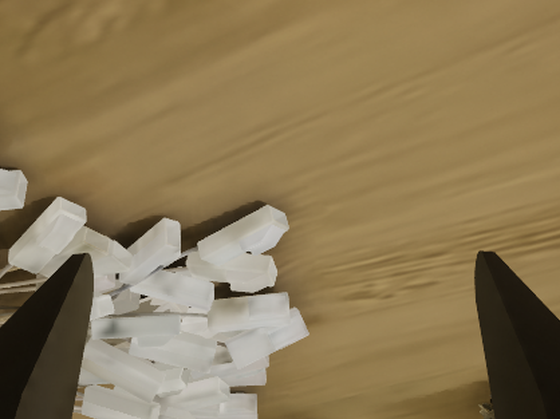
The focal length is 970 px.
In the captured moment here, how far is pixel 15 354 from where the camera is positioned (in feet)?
0.329

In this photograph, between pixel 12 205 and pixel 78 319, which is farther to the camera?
pixel 12 205

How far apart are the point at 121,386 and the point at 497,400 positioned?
202 millimetres

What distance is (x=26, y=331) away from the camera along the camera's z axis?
0.105 metres

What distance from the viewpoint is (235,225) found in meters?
0.276

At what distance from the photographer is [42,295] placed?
112 mm

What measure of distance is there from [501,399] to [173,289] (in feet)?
0.628

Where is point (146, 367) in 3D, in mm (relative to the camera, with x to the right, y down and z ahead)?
(-41, 48, 298)

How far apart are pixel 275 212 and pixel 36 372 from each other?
0.179 m

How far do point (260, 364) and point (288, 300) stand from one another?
2.8 centimetres

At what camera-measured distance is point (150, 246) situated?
0.914 feet

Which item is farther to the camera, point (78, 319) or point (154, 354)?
point (154, 354)

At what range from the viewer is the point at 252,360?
0.311 meters

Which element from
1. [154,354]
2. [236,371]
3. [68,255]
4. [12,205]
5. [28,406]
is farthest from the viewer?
[236,371]

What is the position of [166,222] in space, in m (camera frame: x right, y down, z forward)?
(-0.032, 0.004, 0.279)

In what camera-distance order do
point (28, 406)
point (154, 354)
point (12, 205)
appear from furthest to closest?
point (154, 354)
point (12, 205)
point (28, 406)

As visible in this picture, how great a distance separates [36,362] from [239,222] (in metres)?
0.177

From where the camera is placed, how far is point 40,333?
104mm

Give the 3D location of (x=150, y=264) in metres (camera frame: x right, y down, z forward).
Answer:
(-0.037, 0.016, 0.281)

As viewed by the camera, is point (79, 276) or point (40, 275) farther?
point (40, 275)

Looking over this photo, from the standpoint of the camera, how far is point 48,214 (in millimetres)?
270

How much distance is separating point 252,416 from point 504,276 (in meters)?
0.267

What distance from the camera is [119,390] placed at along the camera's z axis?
32.0cm
